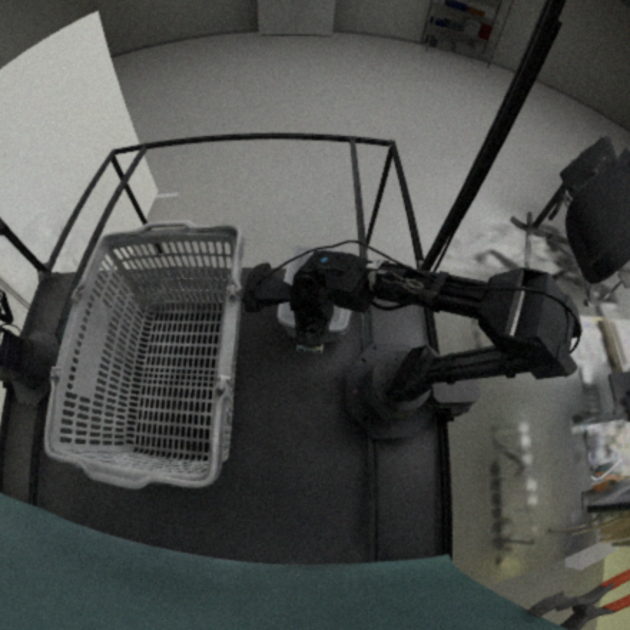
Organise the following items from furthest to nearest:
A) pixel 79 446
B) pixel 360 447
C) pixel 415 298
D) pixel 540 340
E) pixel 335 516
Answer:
pixel 360 447 → pixel 335 516 → pixel 79 446 → pixel 415 298 → pixel 540 340

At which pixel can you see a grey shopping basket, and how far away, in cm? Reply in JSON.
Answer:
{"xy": [115, 476], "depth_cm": 36.5}

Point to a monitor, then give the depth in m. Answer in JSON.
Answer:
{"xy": [626, 503], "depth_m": 0.438}

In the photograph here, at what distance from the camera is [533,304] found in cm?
27.5

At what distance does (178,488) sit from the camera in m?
0.582

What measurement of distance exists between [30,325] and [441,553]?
128.1cm

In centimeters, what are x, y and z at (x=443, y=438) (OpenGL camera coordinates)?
(28.1, -27.0, -63.4)

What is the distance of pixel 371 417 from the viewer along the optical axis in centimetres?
63.7

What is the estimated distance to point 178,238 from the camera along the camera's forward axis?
585 mm

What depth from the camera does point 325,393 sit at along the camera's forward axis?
2.283 ft

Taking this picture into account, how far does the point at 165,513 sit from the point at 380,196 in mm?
1398

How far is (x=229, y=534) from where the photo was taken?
0.545 meters

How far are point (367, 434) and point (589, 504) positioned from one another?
752 mm

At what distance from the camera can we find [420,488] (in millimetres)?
600

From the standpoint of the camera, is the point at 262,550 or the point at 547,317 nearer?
the point at 547,317

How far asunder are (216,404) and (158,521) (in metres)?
0.391

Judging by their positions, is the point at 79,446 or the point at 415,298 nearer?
the point at 415,298

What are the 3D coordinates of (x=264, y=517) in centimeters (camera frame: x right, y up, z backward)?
(-10.9, -41.3, -56.7)

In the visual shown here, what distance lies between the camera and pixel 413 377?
51.0 cm
